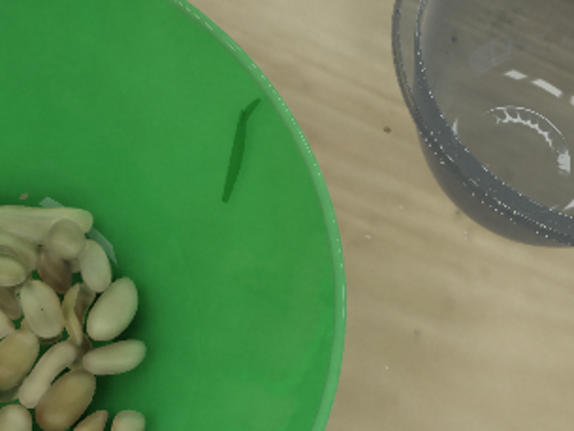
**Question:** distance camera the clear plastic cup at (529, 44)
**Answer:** ~336 millimeters.

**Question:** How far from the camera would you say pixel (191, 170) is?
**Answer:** ~279 millimeters.

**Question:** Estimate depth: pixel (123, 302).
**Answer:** ~282 millimeters.

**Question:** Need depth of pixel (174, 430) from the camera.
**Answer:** ~275 millimeters.

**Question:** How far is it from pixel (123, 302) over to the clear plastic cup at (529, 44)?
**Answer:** ~136 millimeters.

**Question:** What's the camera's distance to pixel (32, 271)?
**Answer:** ~293 millimeters.

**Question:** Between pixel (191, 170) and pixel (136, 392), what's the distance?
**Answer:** ~53 millimeters.

